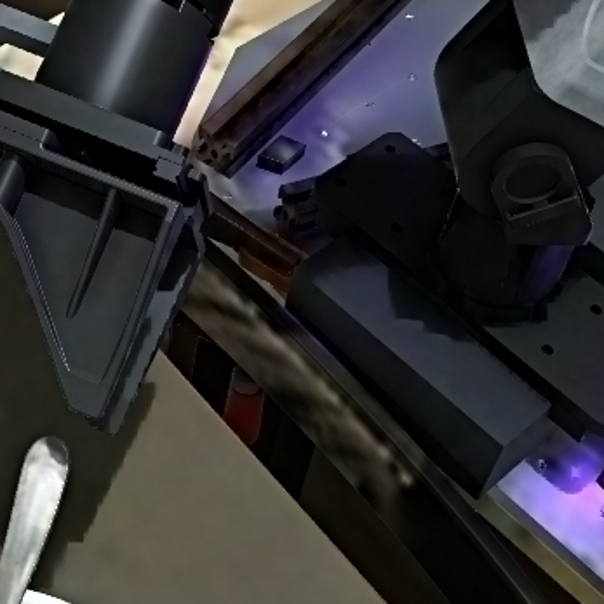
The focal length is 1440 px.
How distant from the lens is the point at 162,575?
0.608m

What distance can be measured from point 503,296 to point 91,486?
22.2 cm

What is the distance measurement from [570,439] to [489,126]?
0.215 metres

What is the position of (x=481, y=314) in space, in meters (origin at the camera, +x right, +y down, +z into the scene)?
(0.087, 0.006, 0.712)

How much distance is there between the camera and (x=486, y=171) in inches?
24.85

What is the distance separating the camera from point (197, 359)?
993 millimetres

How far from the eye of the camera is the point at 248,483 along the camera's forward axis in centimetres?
64.5

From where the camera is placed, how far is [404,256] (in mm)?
732

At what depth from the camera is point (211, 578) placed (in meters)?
0.611

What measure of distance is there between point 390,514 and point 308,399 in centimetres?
7.2

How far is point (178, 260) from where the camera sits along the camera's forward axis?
22.27 inches

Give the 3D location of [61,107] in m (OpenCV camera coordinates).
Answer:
(-0.085, -0.069, 0.510)

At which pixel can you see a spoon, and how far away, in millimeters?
[42,489], 521 millimeters

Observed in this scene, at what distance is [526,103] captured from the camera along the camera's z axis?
602 mm
